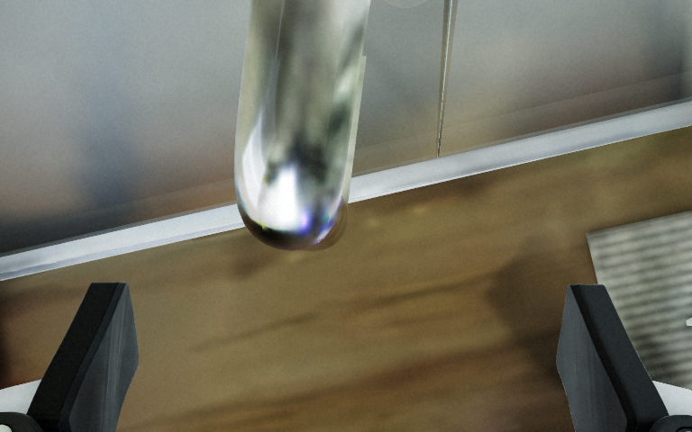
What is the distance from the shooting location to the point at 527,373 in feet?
4.08

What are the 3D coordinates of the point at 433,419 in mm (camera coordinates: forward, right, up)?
(1258, 137, -317)

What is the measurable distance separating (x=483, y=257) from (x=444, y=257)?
0.06m

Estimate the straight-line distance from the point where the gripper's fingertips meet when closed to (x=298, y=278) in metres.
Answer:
1.11

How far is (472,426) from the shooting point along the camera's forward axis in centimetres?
125.2

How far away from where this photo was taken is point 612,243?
47.98 inches

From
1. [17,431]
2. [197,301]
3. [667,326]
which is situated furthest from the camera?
[197,301]

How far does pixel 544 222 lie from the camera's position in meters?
1.24

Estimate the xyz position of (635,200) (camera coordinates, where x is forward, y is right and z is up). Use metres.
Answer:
(1.222, 0.438, 0.024)

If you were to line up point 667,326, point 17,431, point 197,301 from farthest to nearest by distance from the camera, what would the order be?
point 197,301 → point 667,326 → point 17,431

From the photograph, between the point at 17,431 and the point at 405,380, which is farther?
the point at 405,380

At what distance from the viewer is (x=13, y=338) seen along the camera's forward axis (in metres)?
1.33

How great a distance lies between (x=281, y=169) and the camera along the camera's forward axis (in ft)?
0.46

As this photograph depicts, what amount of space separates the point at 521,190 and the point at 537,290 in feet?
0.51

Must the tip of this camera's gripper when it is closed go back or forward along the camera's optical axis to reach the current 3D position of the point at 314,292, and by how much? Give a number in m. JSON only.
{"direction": "forward", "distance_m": 1.103}

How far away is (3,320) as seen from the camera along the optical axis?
52.44 inches

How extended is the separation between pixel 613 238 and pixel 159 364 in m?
0.74

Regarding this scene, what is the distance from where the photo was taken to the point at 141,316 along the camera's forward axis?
4.287 ft

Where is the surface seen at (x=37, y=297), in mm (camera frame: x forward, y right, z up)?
(1325, -505, -134)

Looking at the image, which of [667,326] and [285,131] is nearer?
[285,131]

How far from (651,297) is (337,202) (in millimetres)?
1159

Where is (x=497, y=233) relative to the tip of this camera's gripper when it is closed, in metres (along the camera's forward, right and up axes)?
(1.071, 0.233, -0.012)

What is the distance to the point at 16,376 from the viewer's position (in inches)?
52.38

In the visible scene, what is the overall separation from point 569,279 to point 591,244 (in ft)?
0.21

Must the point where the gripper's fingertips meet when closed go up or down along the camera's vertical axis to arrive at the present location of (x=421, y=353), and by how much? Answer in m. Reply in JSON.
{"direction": "down", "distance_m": 0.199}

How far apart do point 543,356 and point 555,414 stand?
0.295 feet

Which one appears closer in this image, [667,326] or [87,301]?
[87,301]
